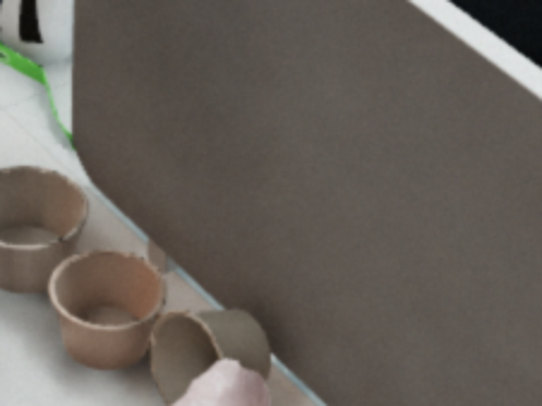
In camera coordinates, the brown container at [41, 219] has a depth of 144 centimeters.
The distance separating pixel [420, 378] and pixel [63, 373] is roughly 26 centimeters.
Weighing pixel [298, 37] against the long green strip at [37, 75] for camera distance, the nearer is pixel [298, 37].
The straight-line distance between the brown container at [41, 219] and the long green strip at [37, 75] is 17 centimeters.
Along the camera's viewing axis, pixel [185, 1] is 127 centimeters out.
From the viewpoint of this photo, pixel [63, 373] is 135 centimeters away.
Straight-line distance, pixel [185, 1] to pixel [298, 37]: 11 centimeters.
